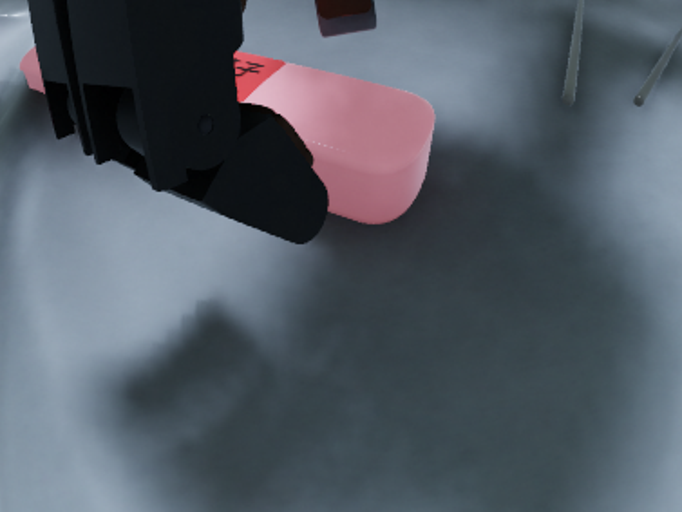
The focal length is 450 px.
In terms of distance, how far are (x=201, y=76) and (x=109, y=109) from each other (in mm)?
20

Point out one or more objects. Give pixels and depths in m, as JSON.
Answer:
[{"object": "metal chopstick", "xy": [574, 60], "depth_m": 0.190}]

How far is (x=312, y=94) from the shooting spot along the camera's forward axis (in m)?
0.132

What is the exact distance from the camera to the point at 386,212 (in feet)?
0.421

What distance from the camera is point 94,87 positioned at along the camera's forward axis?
5.4cm

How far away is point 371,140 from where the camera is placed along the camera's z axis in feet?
0.390

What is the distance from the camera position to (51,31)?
0.055 m

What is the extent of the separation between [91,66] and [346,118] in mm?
85

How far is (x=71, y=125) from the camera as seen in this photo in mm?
76

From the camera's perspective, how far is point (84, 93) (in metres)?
0.053

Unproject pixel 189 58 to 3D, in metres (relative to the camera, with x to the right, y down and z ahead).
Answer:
(-0.018, -0.021, 0.045)

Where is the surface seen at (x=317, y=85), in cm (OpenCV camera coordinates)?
(-0.8, -5.4, 13.5)

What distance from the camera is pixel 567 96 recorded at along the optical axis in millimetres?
169
